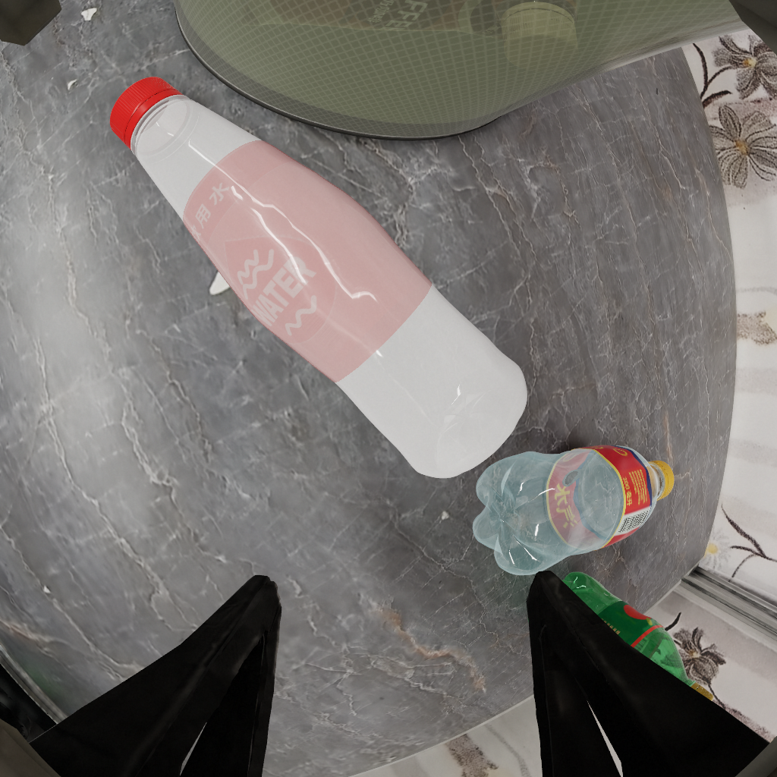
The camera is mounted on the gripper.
Width across the plastic bottle at column 327, row 298, please.
0.051 metres

